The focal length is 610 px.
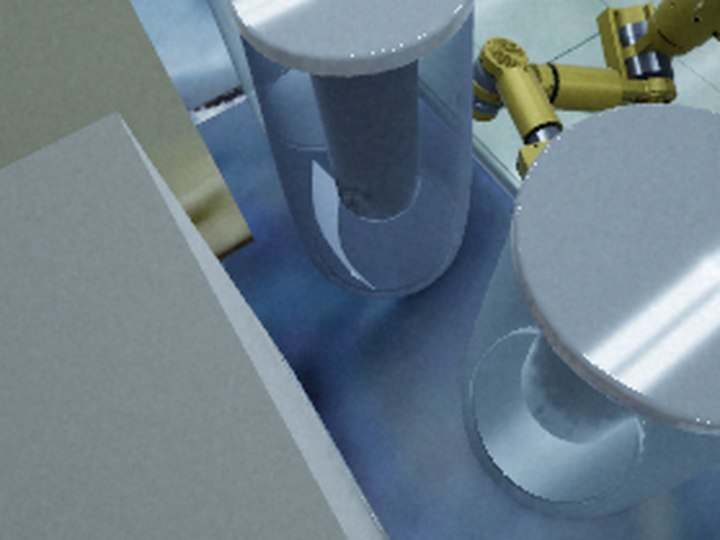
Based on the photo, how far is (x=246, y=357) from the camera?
0.12 m

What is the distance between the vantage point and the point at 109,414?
12.1cm

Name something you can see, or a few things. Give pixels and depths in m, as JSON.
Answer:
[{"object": "lidded glass container", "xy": [682, 360], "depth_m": 0.144}]

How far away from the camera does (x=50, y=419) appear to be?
12.2cm

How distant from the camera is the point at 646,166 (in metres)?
0.16

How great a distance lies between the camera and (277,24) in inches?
7.74

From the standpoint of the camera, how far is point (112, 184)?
14.1 centimetres

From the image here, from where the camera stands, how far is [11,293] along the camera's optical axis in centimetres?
13.3

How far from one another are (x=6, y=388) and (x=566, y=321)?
0.387 ft

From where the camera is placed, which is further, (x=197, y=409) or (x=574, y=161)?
(x=574, y=161)

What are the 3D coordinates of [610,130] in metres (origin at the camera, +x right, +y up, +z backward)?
(0.072, 0.042, -0.168)

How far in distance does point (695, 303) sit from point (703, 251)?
14 millimetres

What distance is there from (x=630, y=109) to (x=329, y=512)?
0.13 m

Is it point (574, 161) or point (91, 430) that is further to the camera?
point (574, 161)

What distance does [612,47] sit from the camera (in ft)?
2.77

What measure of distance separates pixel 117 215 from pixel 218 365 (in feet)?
0.14

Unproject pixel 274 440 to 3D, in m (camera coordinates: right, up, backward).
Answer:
(-0.014, -0.027, -0.117)
